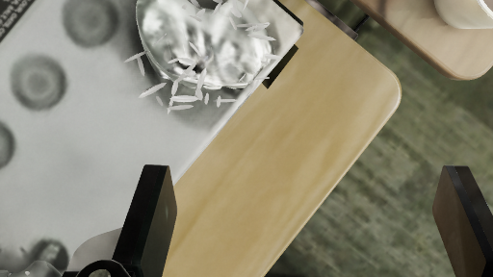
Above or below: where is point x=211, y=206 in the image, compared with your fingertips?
In the image, point x=211, y=206 is below the fingertips.
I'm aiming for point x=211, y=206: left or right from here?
Left, that's it.
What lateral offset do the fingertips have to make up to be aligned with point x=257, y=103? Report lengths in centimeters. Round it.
Looks like 3 centimeters left.
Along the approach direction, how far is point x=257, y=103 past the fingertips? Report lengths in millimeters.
Approximately 226 millimeters.
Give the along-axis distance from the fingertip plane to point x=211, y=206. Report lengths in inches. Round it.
Still 7 inches.
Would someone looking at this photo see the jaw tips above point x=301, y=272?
Yes.
